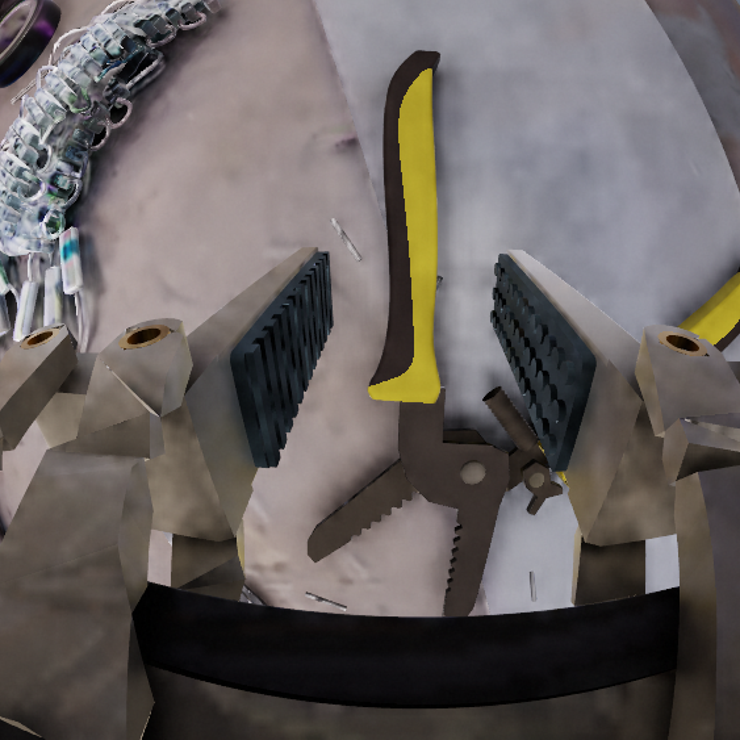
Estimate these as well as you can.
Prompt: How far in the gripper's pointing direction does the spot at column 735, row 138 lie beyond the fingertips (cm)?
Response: 5.3

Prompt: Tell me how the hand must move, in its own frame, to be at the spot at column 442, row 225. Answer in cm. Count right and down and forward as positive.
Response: (0.9, -1.1, 2.8)

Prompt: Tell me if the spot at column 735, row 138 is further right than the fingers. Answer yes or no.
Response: yes

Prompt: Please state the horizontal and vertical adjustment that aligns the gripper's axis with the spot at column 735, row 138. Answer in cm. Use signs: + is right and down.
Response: (13.7, -5.9)

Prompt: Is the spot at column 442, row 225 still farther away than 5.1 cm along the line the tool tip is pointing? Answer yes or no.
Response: no

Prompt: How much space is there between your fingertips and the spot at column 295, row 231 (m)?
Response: 0.049

